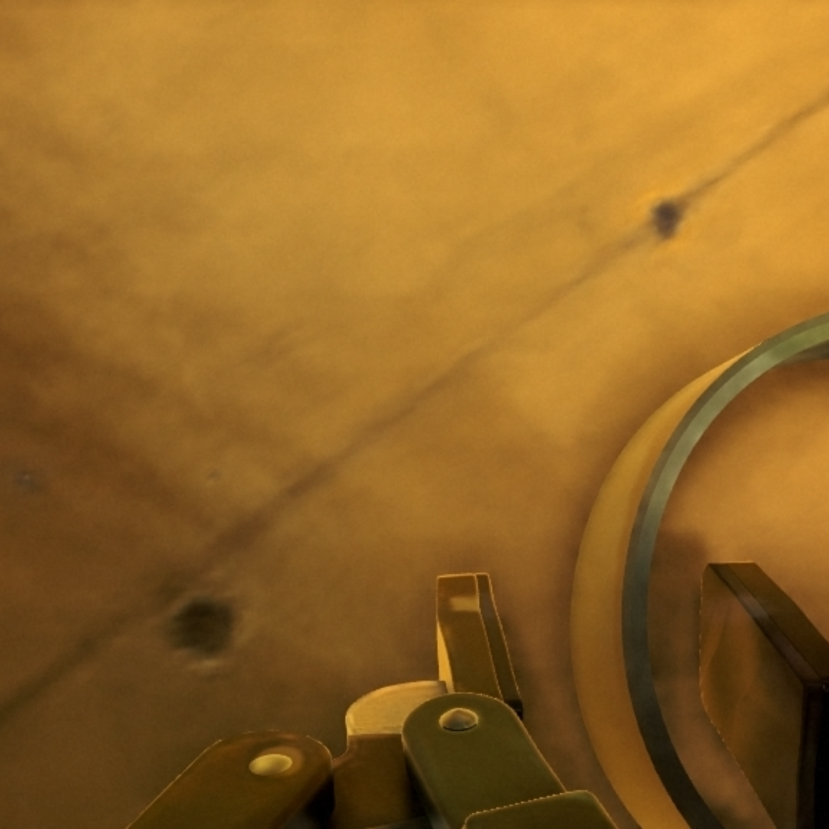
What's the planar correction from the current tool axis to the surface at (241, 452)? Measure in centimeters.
5cm left, 2cm up
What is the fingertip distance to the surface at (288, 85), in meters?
0.09m
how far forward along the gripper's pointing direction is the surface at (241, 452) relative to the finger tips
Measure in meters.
0.02m
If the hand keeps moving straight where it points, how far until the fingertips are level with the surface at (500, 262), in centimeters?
3cm
